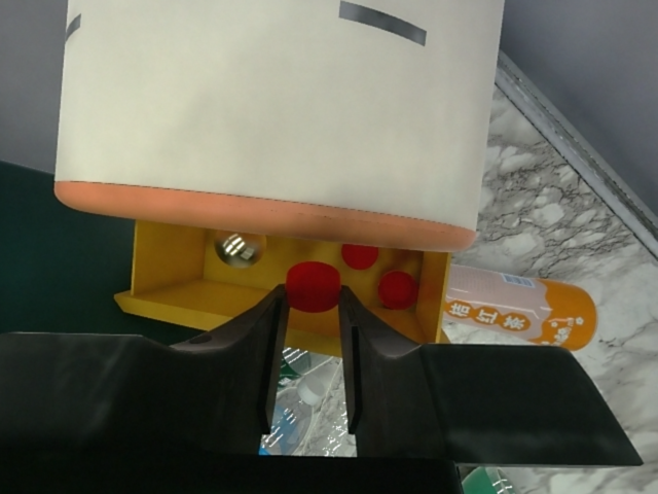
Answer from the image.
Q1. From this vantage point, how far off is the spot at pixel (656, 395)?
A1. 267 millimetres

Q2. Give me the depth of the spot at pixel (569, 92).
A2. 285 millimetres

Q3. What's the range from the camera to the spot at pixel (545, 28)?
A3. 261 millimetres

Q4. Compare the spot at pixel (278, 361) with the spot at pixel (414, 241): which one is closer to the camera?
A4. the spot at pixel (414, 241)

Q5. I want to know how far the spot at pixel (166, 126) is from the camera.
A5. 75 millimetres

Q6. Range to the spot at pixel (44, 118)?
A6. 271 millimetres

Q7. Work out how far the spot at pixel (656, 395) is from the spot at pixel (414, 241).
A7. 395 millimetres

